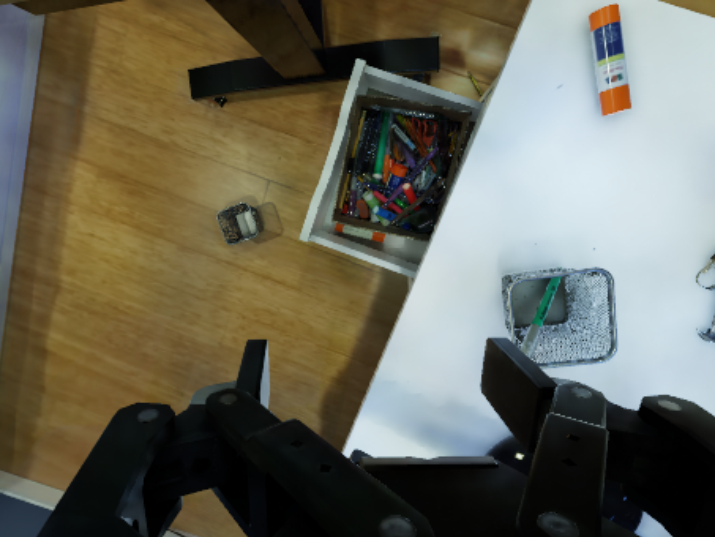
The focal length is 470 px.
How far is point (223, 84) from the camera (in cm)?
114.6
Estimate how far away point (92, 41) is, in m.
1.33
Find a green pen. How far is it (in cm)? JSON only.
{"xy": [539, 318], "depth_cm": 51.1}
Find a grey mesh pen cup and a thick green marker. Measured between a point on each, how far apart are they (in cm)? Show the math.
Grey mesh pen cup: pixel (521, 310), depth ≈ 57.6 cm
Thick green marker: pixel (376, 171), depth ≈ 89.8 cm
Difference across the image ≈ 29.8 cm
Depth difference = 89.8 - 57.6 = 32.2 cm
Distance = sqrt(difference across the image^2 + depth difference^2) = sqrt(29.8^2 + 32.2^2) = 43.9 cm
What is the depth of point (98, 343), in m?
1.56
